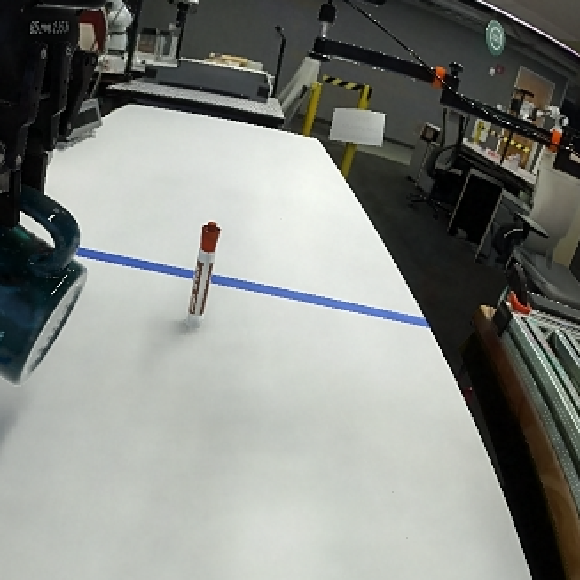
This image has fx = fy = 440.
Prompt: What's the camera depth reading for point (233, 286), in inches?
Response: 22.2 inches

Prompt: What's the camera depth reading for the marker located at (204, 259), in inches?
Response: 16.8 inches

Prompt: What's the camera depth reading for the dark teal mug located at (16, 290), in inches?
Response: 8.6 inches

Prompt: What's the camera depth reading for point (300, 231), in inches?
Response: 31.0 inches

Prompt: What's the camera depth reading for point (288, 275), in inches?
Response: 24.8 inches

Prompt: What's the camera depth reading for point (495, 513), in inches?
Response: 13.8 inches

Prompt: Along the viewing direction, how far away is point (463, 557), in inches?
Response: 11.9 inches

